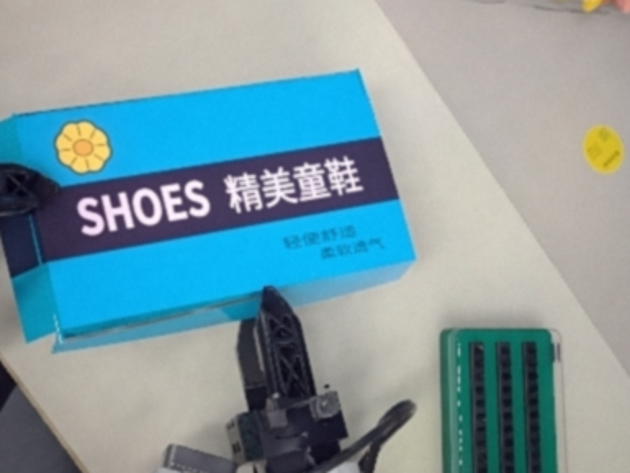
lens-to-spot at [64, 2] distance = 58.2 centimetres
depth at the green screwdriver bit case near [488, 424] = 62.5 centimetres
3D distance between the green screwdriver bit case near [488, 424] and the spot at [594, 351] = 14.2 centimetres
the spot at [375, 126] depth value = 54.4 centimetres
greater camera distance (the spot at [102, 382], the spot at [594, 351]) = The spot at [594, 351]
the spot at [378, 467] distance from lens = 62.2 centimetres
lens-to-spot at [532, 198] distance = 70.1 centimetres
